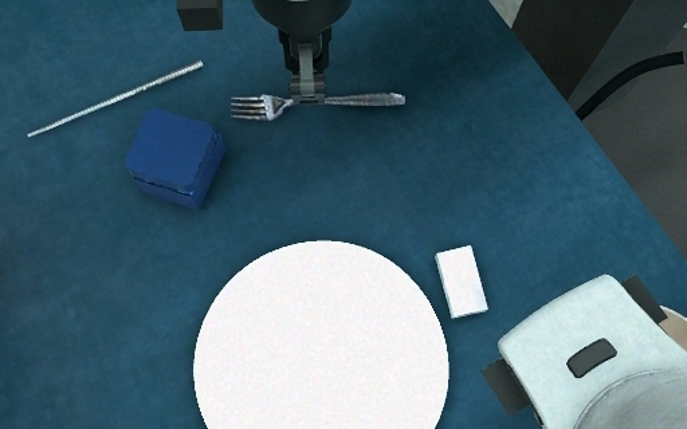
1. How far off is pixel x=675, y=130 from the blue box at x=180, y=156? Answer in cm.
101.2 cm.
2. Measure the straight-line distance from the thin silver stick at x=48, y=126 to the silver fork at x=368, y=98. Answer in cm.
29.9 cm.
3. What distance is the silver fork at x=368, y=98 from the camera at? Answer in cm.
67.0 cm.
4. Quick one: depth of the blue box at x=180, y=156? Answer in cm.
60.1 cm.
5. Tell me how far into the scene the small white box at x=448, y=262 sits, measured from the camera. Answer in cm.
61.7 cm.
6. How far is the thin silver stick at x=48, y=126 from me, looking through this camera? Answer in cm.
66.0 cm.
